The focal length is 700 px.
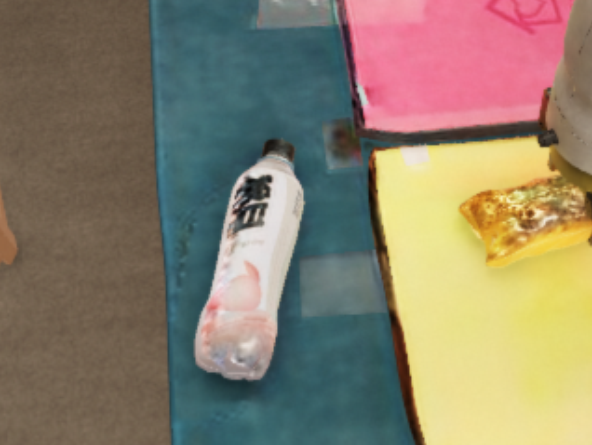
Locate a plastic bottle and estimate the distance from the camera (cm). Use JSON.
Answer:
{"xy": [233, 326], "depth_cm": 53.0}

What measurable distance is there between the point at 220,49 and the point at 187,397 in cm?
35.1

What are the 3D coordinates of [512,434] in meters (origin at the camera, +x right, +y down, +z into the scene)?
(0.171, 0.170, 0.576)

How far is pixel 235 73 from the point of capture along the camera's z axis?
70.0 cm

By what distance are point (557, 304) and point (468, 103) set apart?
20.9 centimetres

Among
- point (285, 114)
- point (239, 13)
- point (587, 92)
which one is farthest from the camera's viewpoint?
point (239, 13)

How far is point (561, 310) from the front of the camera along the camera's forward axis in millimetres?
624

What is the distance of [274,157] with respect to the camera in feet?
2.00

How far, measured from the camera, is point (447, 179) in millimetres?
667

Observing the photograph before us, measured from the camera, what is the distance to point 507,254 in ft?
1.97

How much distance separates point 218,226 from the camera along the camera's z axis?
0.63 metres

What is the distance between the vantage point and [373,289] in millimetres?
619

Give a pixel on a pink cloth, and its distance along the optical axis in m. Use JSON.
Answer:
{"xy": [468, 54], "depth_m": 0.727}

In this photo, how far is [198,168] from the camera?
0.65 m

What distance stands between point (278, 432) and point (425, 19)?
1.449 ft

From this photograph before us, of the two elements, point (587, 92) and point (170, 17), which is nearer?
point (587, 92)

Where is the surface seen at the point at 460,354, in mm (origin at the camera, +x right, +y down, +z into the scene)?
(136, 111, 600)

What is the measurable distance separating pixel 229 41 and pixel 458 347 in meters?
0.37
